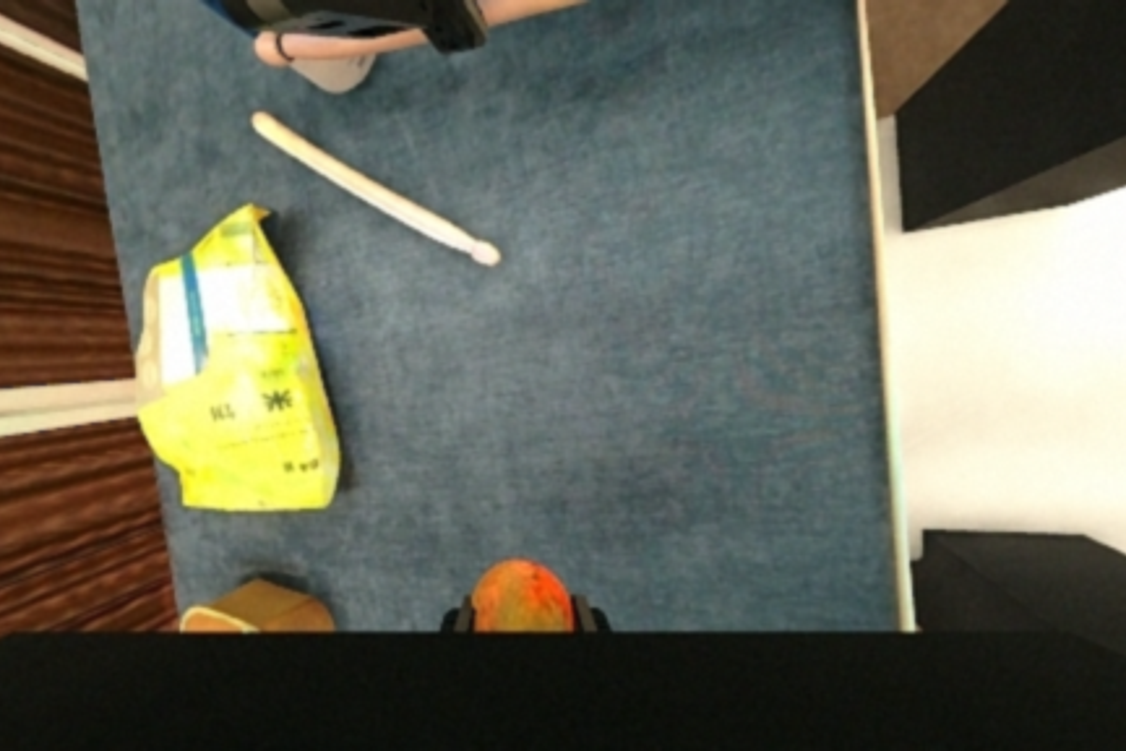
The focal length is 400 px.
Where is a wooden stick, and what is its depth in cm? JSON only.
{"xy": [478, 249], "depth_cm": 25.7}
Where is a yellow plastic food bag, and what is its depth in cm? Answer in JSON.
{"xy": [222, 324], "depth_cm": 29.0}
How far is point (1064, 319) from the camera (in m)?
0.43
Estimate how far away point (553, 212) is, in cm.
25.2
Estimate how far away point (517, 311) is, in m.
0.27
